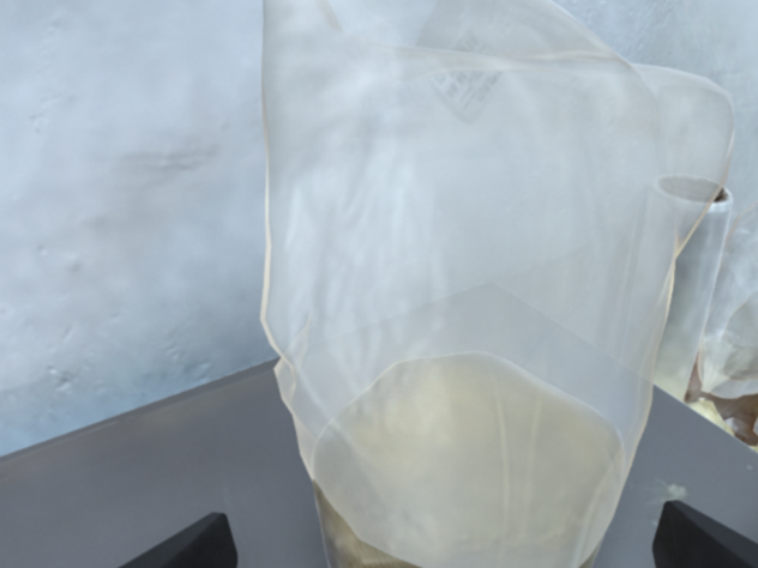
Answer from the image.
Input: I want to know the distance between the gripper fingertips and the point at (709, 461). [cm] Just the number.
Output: 12.5
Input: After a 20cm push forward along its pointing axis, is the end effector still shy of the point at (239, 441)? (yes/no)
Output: no
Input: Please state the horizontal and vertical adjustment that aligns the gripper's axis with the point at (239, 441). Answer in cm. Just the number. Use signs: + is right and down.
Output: [-7.7, 3.9]
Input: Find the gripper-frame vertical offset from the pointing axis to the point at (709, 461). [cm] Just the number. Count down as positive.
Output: 3.8
